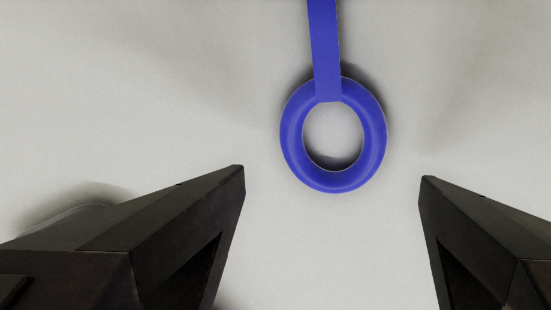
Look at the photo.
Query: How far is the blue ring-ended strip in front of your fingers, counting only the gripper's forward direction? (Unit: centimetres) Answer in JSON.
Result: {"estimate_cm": 1.9}
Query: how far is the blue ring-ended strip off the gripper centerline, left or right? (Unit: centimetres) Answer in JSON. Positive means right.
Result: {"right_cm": -0.3}
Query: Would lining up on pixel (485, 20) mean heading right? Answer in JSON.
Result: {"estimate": true}
